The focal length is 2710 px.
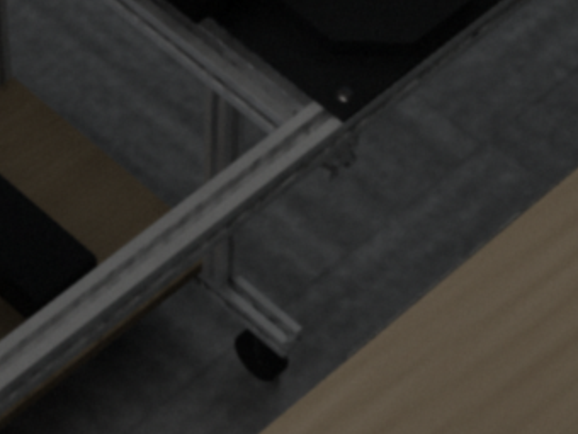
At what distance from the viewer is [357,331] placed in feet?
6.686

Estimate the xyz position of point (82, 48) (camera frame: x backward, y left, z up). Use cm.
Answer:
(-219.4, 16.7, 13.6)

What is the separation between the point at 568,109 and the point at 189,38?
87.2 cm

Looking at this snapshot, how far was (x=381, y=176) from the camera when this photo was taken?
212.7cm

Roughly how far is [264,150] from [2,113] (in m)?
0.786

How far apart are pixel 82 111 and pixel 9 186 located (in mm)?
215

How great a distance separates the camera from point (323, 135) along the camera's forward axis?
128.7 cm

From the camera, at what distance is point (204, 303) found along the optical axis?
2.048 m

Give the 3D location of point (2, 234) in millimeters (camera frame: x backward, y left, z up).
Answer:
(-1927, 203, -12)

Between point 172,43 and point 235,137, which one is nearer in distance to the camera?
point 172,43

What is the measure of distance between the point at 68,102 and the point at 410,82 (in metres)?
0.864

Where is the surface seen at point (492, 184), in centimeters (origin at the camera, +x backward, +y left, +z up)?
(-212.6, -16.0, 2.5)

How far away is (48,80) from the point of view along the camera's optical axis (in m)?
2.173

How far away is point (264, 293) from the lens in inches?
80.92

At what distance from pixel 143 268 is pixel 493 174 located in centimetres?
92.5

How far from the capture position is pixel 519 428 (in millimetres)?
672

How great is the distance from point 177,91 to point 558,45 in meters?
0.315

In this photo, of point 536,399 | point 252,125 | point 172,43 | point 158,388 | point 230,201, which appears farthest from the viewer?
point 252,125

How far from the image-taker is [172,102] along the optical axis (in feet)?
7.099

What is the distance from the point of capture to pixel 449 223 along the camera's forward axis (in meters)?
2.101

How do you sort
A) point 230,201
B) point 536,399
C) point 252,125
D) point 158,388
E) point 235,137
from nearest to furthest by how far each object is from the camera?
point 536,399
point 230,201
point 235,137
point 158,388
point 252,125

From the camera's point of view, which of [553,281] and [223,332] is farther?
[223,332]

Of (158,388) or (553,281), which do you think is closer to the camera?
(553,281)
